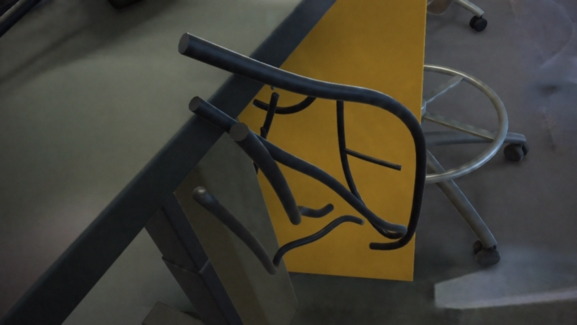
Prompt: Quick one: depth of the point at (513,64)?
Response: 1.74 m

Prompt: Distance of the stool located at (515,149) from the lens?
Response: 1.36 m

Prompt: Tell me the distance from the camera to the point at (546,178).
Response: 1.33 m

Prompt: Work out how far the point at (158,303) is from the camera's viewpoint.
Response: 1.15 m

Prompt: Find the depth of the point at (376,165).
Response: 0.89 m

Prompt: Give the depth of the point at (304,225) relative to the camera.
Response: 1.08 m

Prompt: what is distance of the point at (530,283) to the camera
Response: 1.11 m

